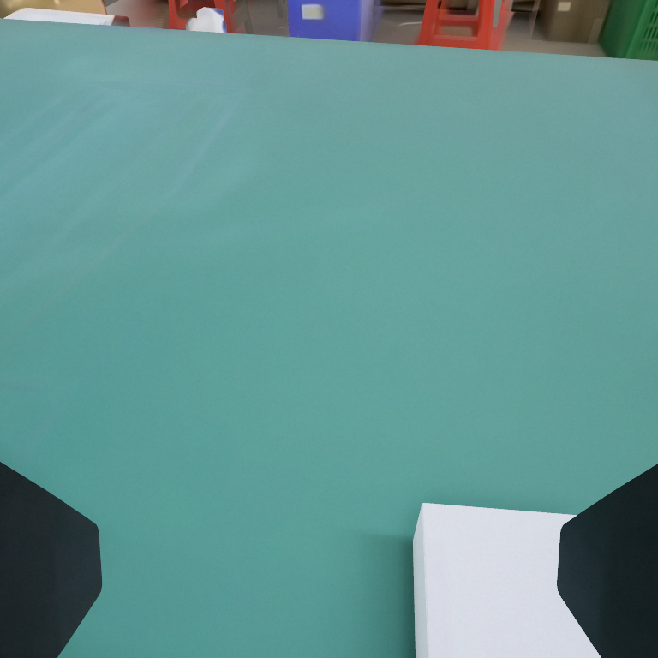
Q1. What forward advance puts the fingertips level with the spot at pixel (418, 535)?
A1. about 93 mm

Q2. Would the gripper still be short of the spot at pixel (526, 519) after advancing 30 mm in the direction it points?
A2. yes

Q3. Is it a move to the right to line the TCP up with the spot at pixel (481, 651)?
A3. yes

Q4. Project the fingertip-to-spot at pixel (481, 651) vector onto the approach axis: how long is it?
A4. about 55 mm

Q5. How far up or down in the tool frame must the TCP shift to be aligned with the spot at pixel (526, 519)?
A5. 40 mm down

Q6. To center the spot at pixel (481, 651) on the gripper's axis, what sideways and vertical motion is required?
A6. 43 mm right, then 63 mm down

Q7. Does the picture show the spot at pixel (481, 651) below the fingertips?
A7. yes

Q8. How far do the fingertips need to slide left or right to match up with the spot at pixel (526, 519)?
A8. 66 mm right

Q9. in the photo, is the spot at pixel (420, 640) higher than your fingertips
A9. no

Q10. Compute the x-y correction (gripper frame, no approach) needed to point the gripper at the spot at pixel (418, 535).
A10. 31 mm right, then 50 mm down

